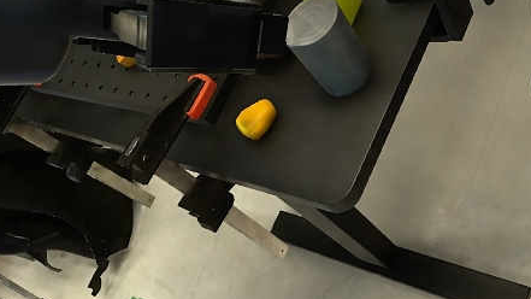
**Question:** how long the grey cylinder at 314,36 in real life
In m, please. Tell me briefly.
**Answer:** Estimated 0.073m.

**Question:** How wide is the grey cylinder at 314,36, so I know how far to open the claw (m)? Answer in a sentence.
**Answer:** It's about 0.043m across.

